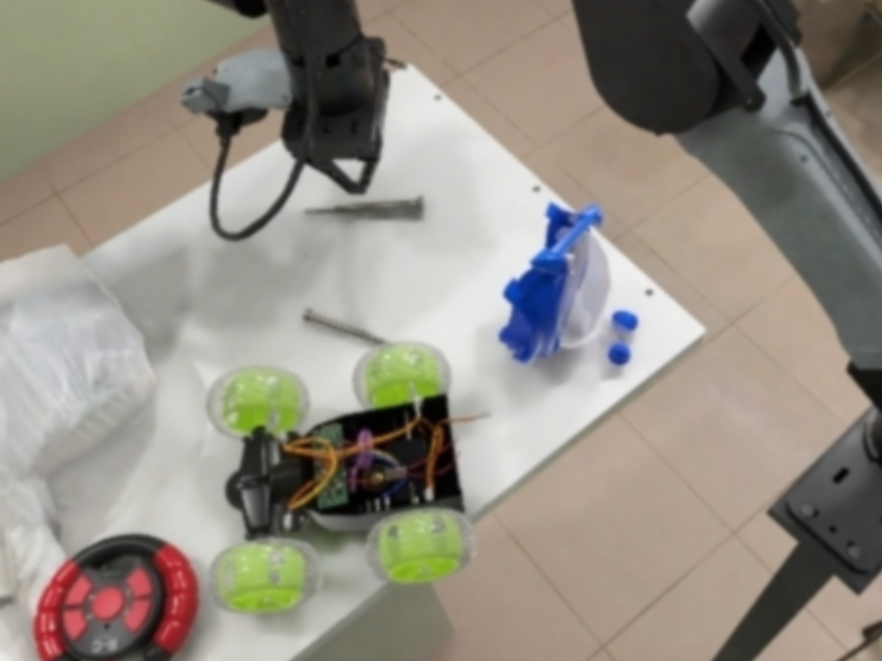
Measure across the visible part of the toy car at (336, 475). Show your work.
Physical size ≈ 15.7 cm
Opposite edges: (225, 494), (457, 456)
Size in pixels = sqrt((457 - 225)^2 + (494 - 456)^2) = 235 px
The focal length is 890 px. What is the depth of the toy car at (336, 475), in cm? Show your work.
Depth = focal length * physical size / size in pixels = 890 * 15.7 / 235 = 59.5 cm
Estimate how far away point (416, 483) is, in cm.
59.7
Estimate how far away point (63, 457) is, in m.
0.64
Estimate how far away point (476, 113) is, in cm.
214.6
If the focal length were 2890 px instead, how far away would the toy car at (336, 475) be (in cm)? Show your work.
Depth = focal length * physical size / size in pixels = 2890 * 15.7 / 235 = 193.1 cm
